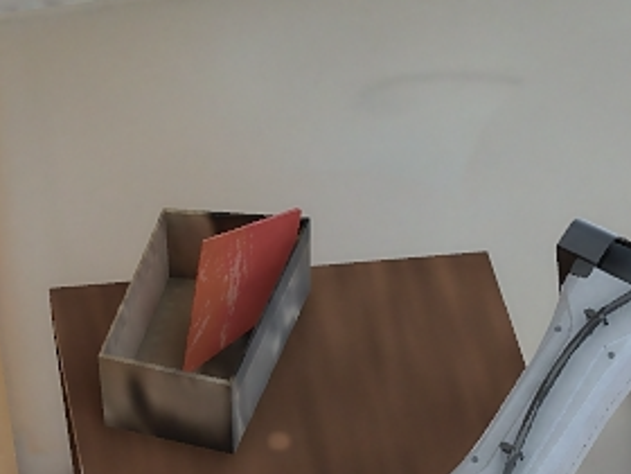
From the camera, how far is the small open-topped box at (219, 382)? 5.6 ft
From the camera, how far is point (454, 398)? 5.9 ft
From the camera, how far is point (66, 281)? 7.0 ft
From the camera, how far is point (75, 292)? 6.0 ft
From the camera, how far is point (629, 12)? 7.5 ft
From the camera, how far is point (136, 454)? 5.8 ft
